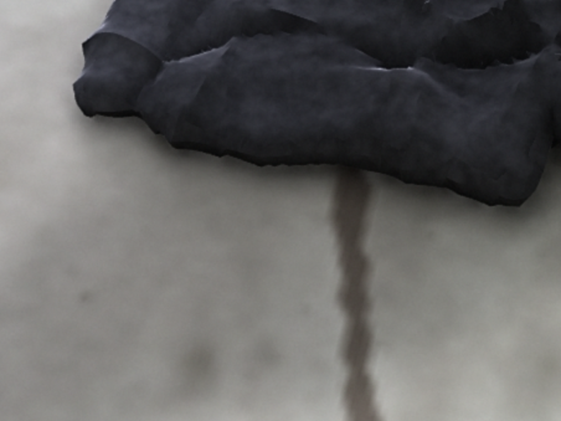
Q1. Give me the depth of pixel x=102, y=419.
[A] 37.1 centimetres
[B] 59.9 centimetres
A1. B

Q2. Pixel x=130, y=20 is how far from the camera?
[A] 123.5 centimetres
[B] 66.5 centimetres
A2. B

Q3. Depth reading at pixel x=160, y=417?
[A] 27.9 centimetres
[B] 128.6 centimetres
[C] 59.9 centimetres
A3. C

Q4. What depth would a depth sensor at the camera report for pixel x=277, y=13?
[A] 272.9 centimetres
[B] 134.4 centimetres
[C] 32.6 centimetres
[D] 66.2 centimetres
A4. D

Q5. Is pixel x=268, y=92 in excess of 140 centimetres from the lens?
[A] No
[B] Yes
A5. A

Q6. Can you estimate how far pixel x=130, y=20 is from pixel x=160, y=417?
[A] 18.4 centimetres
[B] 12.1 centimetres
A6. B

